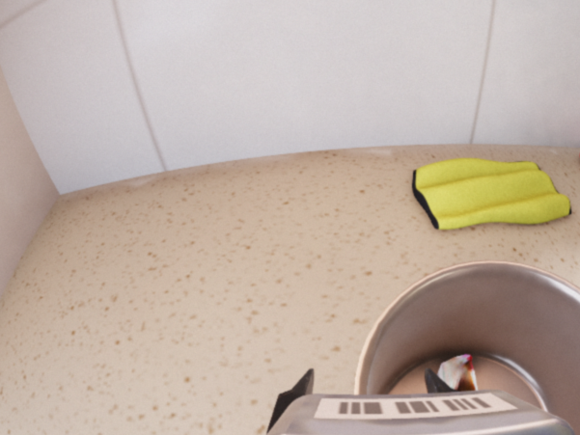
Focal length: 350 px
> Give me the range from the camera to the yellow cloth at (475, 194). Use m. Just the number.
0.450
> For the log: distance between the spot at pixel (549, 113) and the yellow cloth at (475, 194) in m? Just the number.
0.311
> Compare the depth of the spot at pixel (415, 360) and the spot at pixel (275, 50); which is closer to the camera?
spot at pixel (415, 360)
